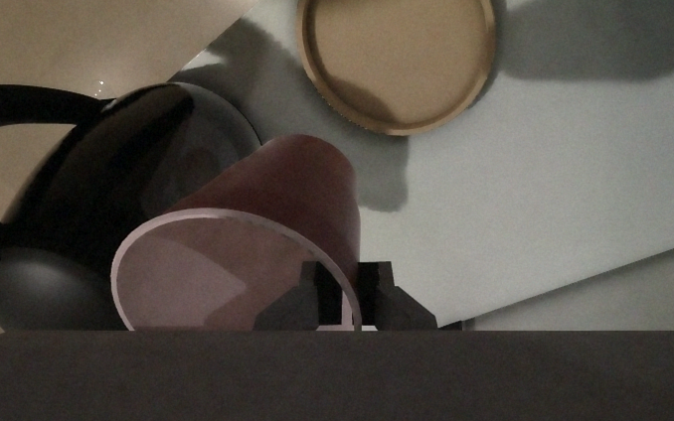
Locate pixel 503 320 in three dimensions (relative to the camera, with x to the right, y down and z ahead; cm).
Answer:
(18.6, 12.3, 50.3)

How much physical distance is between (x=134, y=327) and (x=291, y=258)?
0.084m

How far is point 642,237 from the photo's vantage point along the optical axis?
428 mm

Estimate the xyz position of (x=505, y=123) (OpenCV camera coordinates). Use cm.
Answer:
(14.6, -7.5, 39.3)

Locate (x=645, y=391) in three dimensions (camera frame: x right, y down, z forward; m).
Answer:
(0.070, 0.041, 0.101)

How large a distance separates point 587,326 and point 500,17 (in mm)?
297

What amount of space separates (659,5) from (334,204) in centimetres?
31.4

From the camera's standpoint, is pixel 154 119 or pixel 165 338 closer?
pixel 165 338

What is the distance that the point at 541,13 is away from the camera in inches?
13.46

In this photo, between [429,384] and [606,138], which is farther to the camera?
[606,138]

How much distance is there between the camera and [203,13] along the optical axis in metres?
1.156

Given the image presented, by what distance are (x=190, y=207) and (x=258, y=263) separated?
0.284 ft

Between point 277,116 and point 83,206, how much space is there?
199 millimetres

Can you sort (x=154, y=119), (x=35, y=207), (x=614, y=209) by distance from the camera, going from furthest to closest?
1. (x=614, y=209)
2. (x=154, y=119)
3. (x=35, y=207)

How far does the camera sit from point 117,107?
13.99 inches

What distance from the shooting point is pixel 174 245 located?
18.5 centimetres

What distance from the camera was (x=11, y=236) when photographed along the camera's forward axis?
0.269 meters

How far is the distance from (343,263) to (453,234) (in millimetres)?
339

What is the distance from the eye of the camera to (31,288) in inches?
10.49

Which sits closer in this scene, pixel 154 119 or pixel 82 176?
pixel 82 176

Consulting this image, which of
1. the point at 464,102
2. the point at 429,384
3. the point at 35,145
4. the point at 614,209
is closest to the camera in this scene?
the point at 429,384

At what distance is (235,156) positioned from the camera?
0.378 metres

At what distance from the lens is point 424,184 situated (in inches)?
17.35
